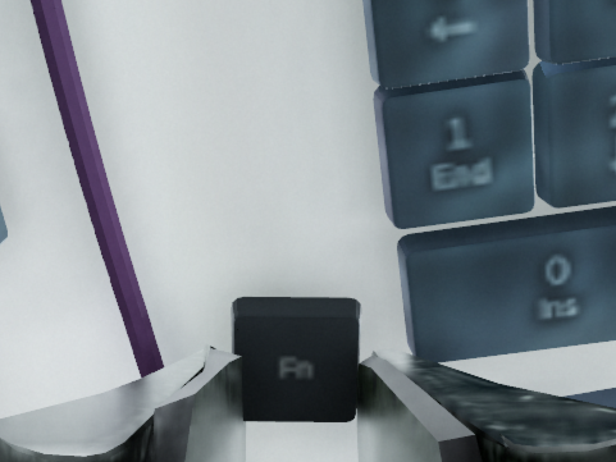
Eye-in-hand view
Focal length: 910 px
Operator: Depth to the black keycap seen at [313, 362], please.
Robot: Maybe 107 millimeters.
Operator: From this vantage point, how far off is the purple keyboard cord seen at [83, 163]?
Robot: The camera is 101 millimeters from the purple keyboard cord seen at [83, 163].
Operator: which is nearer, point [410, 209] or point [570, 430]
Robot: Point [570, 430] sits closer.
Operator: How far from the purple keyboard cord seen at [83, 163] is the black keycap seen at [313, 362]?
Robot: 35 millimeters
Operator: Quick check: how far is point [410, 209] from point [478, 252]?
Robot: Approximately 9 millimeters.
Operator: Estimate the distance between the camera and point [584, 174].
Robot: Maybe 99 millimeters.
Operator: How far does point [573, 115] lie from the point of view of this shot?
Robot: It's roughly 96 millimeters from the lens.
Operator: Length of the straight line joining point [584, 174] and point [455, 186]?
Robot: Estimated: 14 millimeters.
